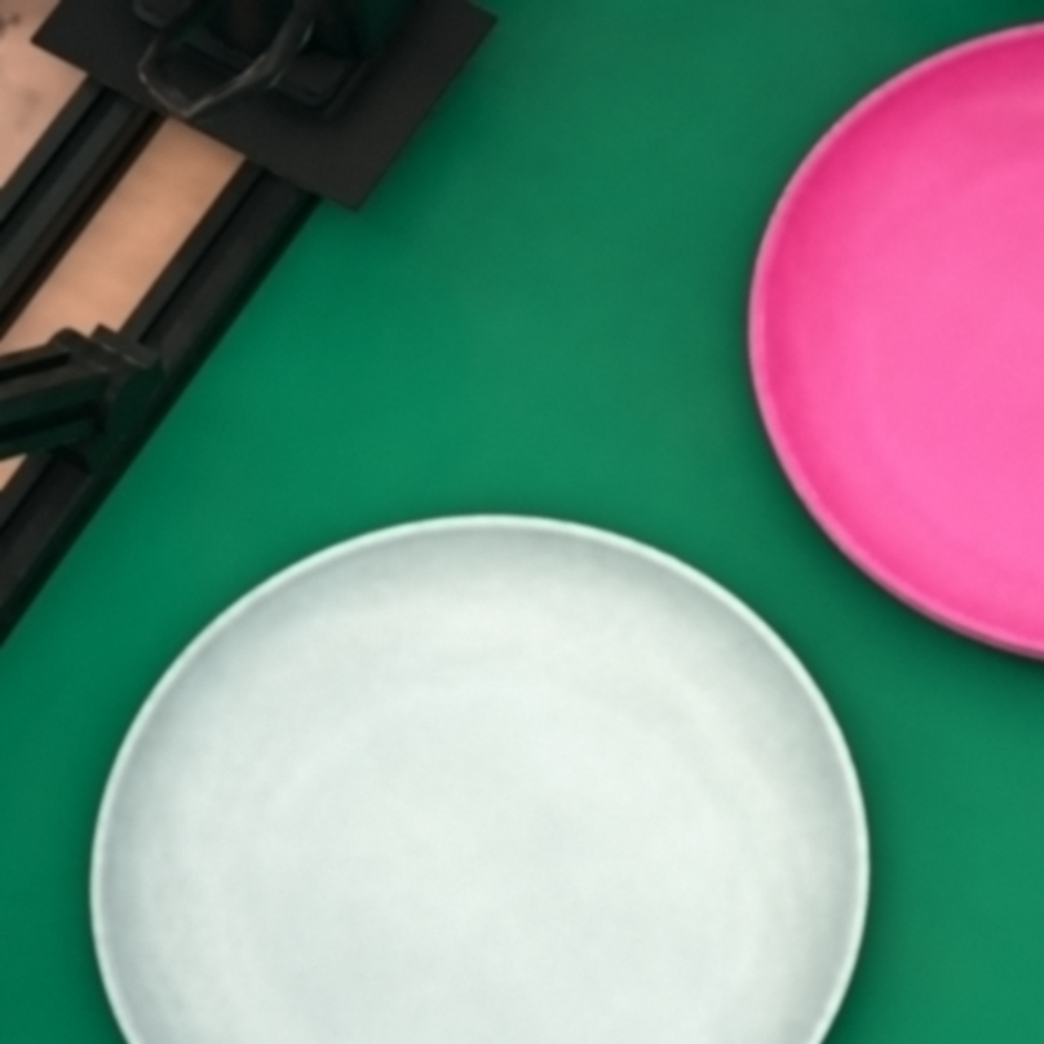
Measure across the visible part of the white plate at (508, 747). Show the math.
Physical size ≈ 19.9 cm
Opposite edges: (92, 879), (867, 879)
Size in pixels = 867 - 92 = 775 px
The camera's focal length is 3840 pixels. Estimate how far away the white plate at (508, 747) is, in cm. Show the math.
Depth = focal length × physical size / size in pixels = 3840 × 19.9 / 775 = 98.6 cm
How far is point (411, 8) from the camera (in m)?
1.08
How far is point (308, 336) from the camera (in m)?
1.08
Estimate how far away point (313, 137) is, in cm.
107.9
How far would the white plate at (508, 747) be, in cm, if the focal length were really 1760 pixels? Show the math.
Depth = focal length × physical size / size in pixels = 1760 × 19.9 / 775 = 45.2 cm
